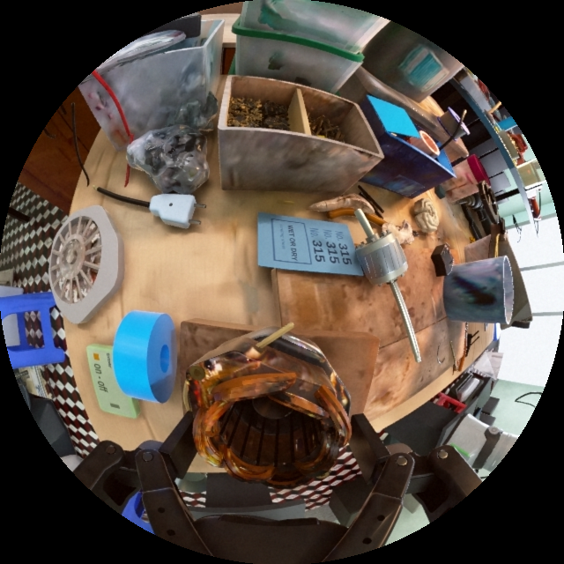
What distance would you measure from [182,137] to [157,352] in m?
0.200

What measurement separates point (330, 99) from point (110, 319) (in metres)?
0.332

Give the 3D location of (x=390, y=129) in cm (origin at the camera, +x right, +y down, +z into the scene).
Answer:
(10.9, -15.2, 13.1)

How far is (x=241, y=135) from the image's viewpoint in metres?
0.112

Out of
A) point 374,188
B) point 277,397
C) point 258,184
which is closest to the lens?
point 277,397

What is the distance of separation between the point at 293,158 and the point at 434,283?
0.249 metres

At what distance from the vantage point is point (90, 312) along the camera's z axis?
0.427 ft

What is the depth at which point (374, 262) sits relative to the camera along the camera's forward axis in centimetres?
15.7

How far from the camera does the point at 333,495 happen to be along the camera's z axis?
0.715 meters

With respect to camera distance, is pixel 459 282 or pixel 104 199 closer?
pixel 104 199

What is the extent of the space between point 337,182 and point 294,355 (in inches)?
7.02

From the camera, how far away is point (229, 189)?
187mm

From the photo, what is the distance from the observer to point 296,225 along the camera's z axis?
7.71 inches

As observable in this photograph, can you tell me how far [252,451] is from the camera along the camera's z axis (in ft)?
0.246

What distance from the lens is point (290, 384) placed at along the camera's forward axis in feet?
0.221

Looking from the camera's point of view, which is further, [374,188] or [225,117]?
[374,188]

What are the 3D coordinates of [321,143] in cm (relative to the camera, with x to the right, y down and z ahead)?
(3.1, -10.9, 12.5)

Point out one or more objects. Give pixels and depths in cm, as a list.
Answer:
- blue tape roll [140, 355]: 9.5 cm
- blue sandpaper sheet [287, 253]: 17.5 cm
- light grey fan grille [74, 272]: 12.5 cm
- copper stator [263, 377]: 6.6 cm
- bag [174, 166]: 13.9 cm
